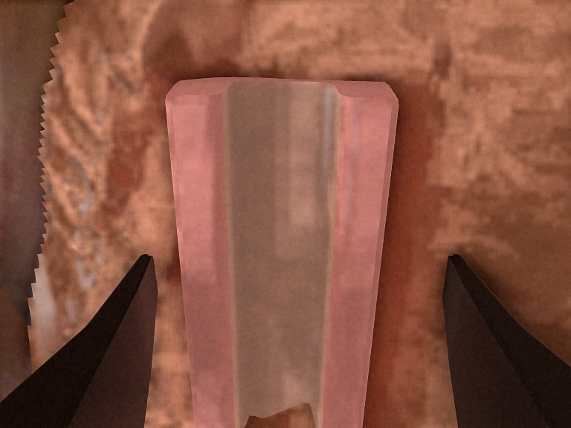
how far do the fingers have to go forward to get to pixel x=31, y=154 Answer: Around 10 mm.
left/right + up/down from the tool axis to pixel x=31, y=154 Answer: Left 66 mm; up 28 mm.
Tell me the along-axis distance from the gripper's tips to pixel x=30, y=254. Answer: Around 12 mm.
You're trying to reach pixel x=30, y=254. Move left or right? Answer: Left.
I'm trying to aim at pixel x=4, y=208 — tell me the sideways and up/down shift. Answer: Left 76 mm; up 14 mm.
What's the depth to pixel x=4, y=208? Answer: Around 138 mm.
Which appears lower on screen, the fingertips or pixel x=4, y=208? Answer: The fingertips.
